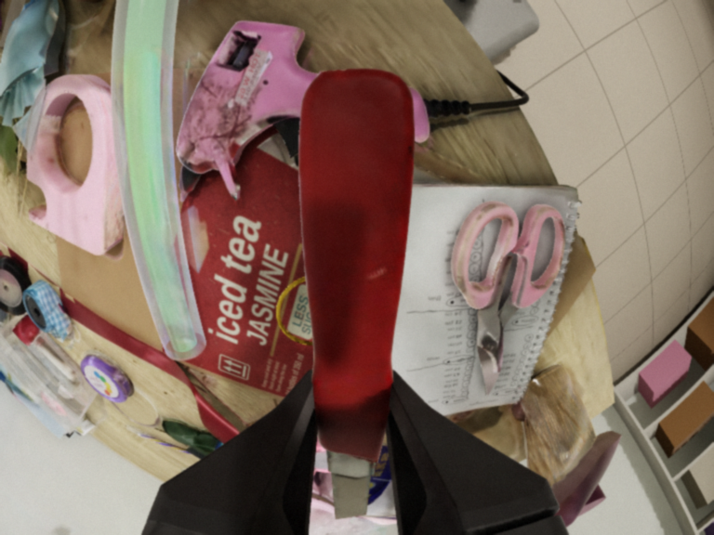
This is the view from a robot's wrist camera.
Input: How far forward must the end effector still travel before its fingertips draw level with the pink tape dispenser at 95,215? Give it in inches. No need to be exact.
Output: 3 inches from the fingertips.
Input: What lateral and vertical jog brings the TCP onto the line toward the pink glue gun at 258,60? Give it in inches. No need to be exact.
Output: 2 inches to the left and 5 inches up should do it.
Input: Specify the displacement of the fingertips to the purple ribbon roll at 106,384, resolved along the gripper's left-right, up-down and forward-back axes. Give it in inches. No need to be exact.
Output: I'd say 11 inches to the left, 5 inches down and 4 inches forward.
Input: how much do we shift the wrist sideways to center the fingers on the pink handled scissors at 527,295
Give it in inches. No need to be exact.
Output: Roughly 5 inches to the right for the pink handled scissors at 527,295.
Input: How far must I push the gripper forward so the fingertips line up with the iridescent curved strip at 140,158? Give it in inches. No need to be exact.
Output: About 2 inches along the axis.
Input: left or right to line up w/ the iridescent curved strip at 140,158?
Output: Pretty sure it's left.
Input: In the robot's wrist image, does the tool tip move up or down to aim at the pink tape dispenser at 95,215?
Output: Go up.
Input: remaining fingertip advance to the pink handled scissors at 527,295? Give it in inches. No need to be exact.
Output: Estimated 3 inches.
